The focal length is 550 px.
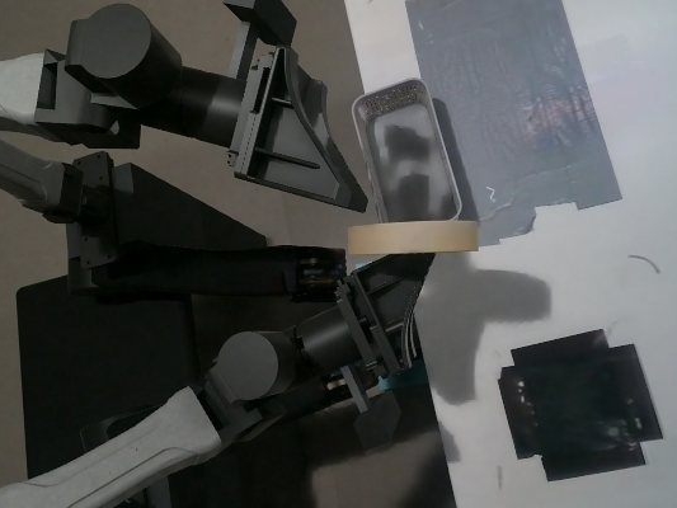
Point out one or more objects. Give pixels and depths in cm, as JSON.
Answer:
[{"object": "beige tape", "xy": [391, 240], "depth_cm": 43.0}, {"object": "small grey container", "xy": [405, 149], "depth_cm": 70.5}]

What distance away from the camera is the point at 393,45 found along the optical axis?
73.7cm

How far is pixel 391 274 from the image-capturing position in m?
0.51

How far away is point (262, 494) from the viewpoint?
1.13 m

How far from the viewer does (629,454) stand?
1.939 ft

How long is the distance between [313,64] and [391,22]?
91.5cm

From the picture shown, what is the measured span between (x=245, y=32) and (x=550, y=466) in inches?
21.07

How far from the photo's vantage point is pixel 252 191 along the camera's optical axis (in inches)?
62.62

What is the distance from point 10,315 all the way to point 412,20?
158.3 centimetres

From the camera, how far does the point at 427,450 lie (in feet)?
4.45

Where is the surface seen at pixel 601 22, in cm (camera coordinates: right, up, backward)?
(31.6, 27.9, -67.6)

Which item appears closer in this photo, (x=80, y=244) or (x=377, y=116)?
(x=377, y=116)

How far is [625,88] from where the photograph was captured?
656mm

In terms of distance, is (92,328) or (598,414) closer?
(598,414)

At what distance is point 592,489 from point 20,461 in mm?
1633

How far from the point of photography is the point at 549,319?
633 millimetres

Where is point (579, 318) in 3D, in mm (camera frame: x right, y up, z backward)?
(269, -72, -625)

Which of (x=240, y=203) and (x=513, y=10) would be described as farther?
(x=240, y=203)
